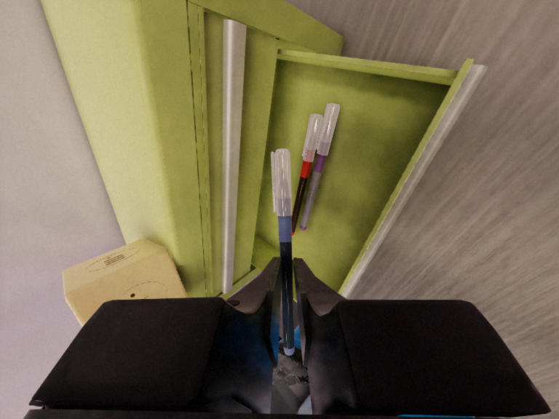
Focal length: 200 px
**Operator check: the dark brown pen seen at [306, 164] left or right of TCP? Tell me briefly.**
Right, judging by the image.

**Whether the pale purple pen seen at [314, 187] is to the gripper's right.**
yes

**Along the gripper's pointing direction, would the pale purple pen seen at [314, 187] lie beyond a 0.2m advance?**
no

